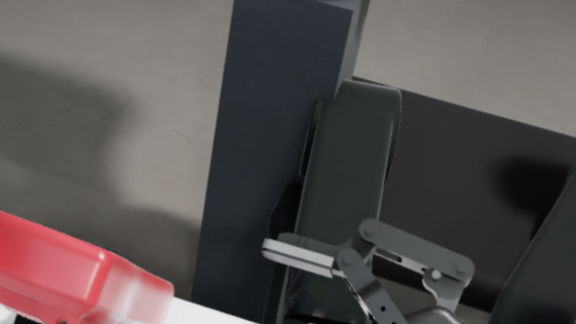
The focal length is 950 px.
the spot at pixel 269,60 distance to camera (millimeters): 1144
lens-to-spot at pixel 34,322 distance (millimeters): 536
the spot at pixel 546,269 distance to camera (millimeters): 990
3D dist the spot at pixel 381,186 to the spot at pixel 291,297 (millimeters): 202
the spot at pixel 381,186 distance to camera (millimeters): 1057
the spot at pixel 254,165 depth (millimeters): 1232
